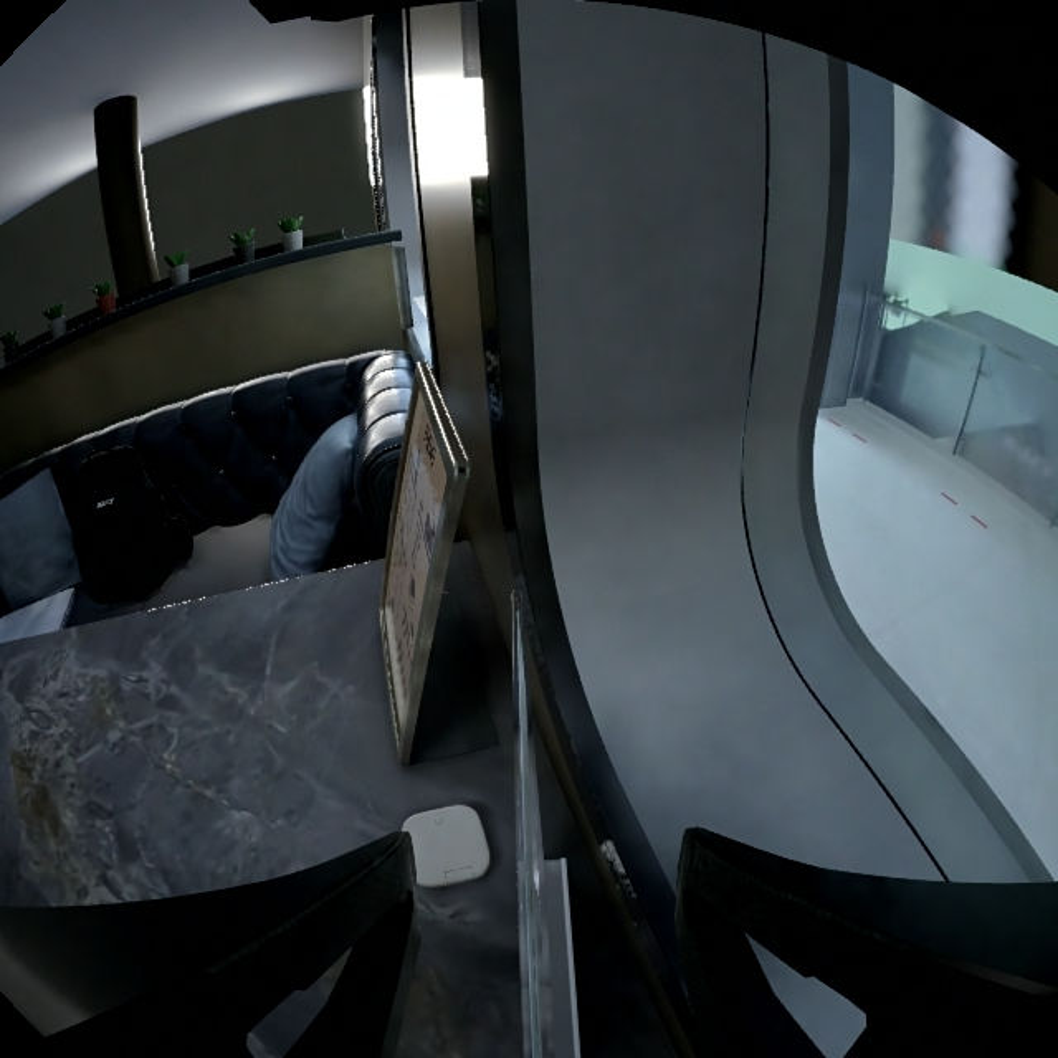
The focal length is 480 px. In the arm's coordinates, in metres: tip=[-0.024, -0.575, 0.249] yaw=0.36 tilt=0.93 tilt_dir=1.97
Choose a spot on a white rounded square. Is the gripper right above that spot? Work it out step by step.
White rounded square: pixel (438, 847)
Going straight down, the gripper lands at: (551, 956)
Gap right in the image ≈ -0.089 m
Gap up in the image ≈ 0.090 m
Image right, in the arm's axes = (cos(yaw), sin(yaw)) = (cos(0.36), sin(0.36)) = (0.936, 0.352)
Image up, in the arm's axes = (-sin(yaw), cos(yaw)) = (-0.352, 0.936)
Move = gap right × image right + gap up × image up = -0.089 × (0.936, 0.352) + 0.090 × (-0.352, 0.936) = (-0.115, 0.053) m
Goal = tip + move = (-0.024, -0.575) + (-0.115, 0.053) = (-0.139, -0.522) m
Distance to move = √((-0.115)² + 0.053²) = 0.127 m
Lined up (within 0.02 m)? 0.127 ≥ 0.02, so no
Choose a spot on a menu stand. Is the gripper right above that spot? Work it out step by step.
Menu stand: pixel (422, 663)
Going straight down, the gripper lands at: (551, 956)
Gap right in the image ≈ -0.085 m
Gap up in the image ≈ 0.181 m
Image right, in the arm's axes = (cos(yaw), sin(yaw)) = (cos(0.36), sin(0.36)) = (0.936, 0.352)
Image up, in the arm's axes = (-sin(yaw), cos(yaw)) = (-0.352, 0.936)
Move = gap right × image right + gap up × image up = -0.085 × (0.936, 0.352) + 0.181 × (-0.352, 0.936) = (-0.143, 0.139) m
Goal = tip + move = (-0.024, -0.575) + (-0.143, 0.139) = (-0.167, -0.436) m
Distance to move = √((-0.143)² + 0.139²) = 0.199 m
Lined up (within 0.02 m)? 0.199 ≥ 0.02, so no
